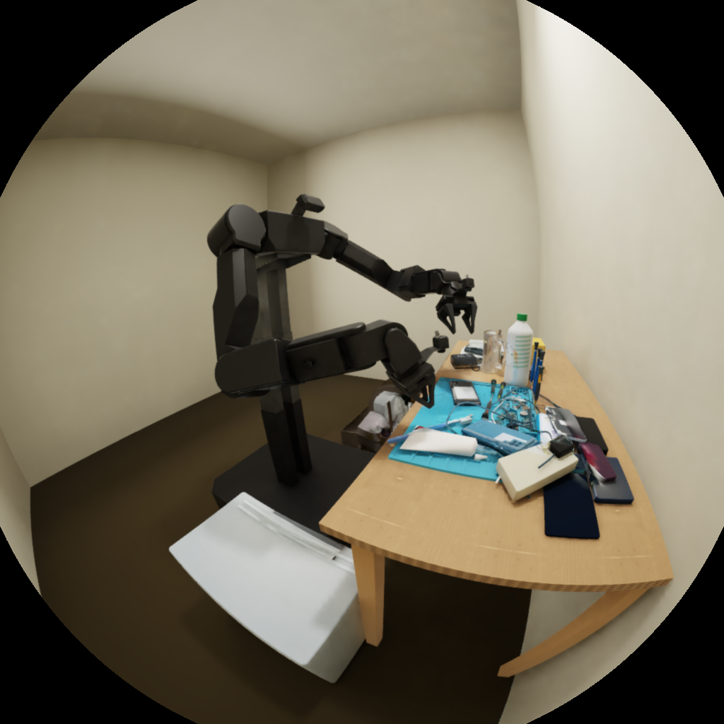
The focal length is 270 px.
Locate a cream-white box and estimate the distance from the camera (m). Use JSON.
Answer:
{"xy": [516, 478], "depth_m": 0.360}

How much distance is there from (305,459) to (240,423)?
118.3cm

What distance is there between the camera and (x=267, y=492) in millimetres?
987

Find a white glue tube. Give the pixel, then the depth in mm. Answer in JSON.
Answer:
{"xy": [459, 444], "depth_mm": 471}

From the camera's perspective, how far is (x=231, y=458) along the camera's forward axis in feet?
5.142

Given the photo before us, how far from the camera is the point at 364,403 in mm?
2298

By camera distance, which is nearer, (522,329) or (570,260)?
(522,329)

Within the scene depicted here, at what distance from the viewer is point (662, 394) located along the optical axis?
10.92 inches

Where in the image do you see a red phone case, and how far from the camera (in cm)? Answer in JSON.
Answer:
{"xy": [599, 465], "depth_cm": 34.1}

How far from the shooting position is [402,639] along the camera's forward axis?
556mm

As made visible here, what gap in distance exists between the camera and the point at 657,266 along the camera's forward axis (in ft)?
0.941

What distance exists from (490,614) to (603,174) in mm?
1451

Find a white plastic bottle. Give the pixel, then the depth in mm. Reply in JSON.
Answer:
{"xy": [520, 356], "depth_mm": 722}

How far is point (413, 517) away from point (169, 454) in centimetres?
192.1

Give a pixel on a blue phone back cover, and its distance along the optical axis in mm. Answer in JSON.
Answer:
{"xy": [512, 438], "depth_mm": 464}

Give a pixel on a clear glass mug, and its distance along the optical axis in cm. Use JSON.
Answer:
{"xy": [493, 364], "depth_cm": 87.0}

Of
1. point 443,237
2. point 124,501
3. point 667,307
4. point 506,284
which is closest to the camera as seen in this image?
point 667,307

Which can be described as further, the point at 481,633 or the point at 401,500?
the point at 481,633

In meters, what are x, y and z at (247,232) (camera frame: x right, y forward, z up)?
(-0.273, 0.562, 0.308)

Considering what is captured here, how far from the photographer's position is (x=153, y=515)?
3.293 feet

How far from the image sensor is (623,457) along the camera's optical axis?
0.366 m

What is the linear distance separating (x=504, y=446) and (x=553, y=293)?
135.6 cm

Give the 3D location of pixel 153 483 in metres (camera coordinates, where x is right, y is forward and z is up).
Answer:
(-1.295, 1.240, -0.754)
